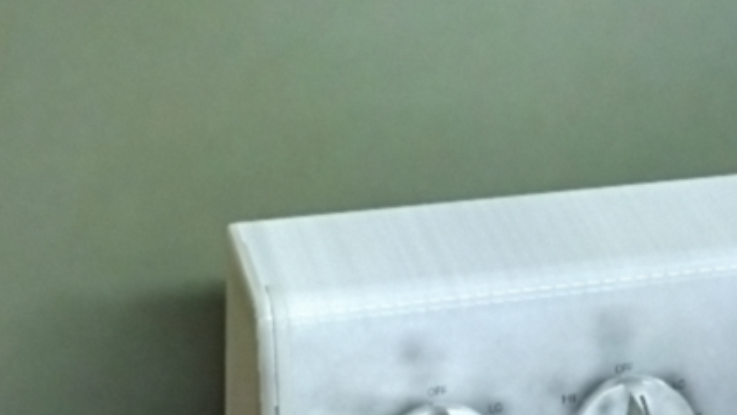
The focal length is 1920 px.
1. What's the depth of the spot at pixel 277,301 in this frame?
66.9 centimeters
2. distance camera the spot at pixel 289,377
67.1 centimeters
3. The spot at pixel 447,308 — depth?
68.1 centimeters
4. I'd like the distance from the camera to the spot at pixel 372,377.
68.0 centimeters
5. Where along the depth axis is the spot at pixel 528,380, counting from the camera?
69.6 centimeters
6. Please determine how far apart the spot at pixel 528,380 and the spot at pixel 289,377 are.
8.9 centimeters
